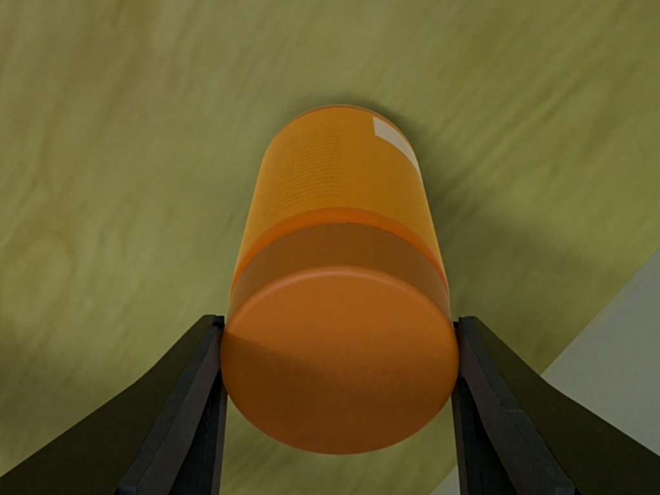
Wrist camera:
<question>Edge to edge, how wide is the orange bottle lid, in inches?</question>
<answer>2 inches.</answer>
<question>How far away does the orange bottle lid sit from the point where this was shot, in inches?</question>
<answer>6 inches.</answer>
